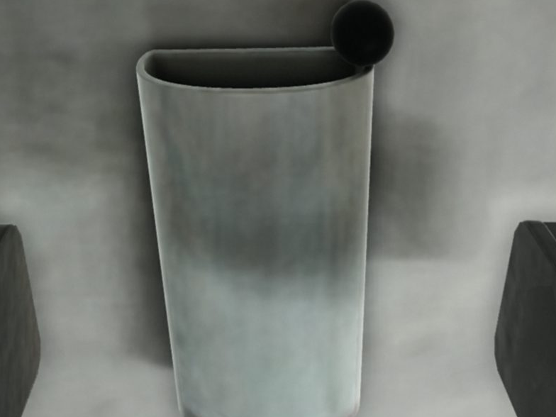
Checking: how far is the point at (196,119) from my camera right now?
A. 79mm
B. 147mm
A.
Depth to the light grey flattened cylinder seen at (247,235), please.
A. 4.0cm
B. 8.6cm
B.
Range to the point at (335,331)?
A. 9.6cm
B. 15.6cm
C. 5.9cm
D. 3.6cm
A.
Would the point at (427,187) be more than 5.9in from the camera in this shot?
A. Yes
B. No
B.
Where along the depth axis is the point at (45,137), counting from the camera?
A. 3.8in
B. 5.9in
A.
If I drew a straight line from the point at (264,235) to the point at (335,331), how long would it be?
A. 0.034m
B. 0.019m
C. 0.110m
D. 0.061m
B.
